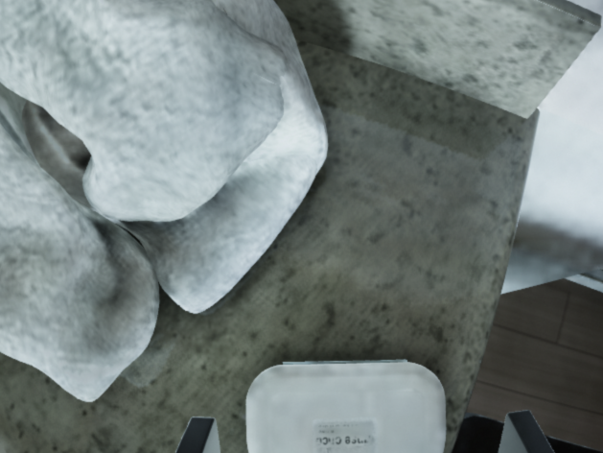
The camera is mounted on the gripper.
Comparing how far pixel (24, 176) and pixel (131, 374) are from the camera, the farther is pixel (131, 374).
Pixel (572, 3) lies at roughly 160 millimetres from the camera.
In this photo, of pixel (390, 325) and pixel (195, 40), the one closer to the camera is pixel (195, 40).
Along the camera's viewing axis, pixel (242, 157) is 188 millimetres out.
